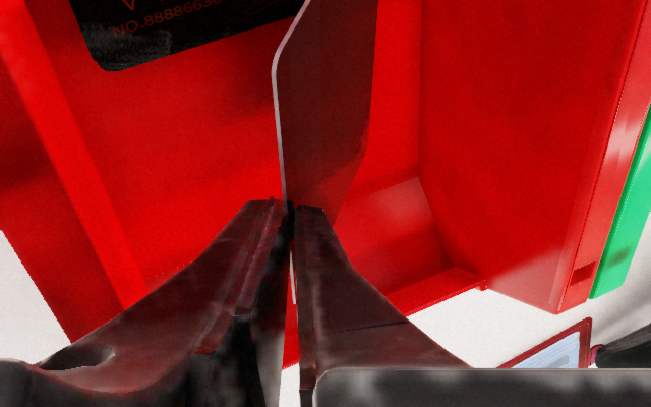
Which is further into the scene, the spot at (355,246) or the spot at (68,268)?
spot at (355,246)
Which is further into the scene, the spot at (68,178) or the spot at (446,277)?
spot at (446,277)
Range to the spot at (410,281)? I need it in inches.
9.8
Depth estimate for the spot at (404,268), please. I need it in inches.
9.8
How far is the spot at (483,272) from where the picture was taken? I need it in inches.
9.1
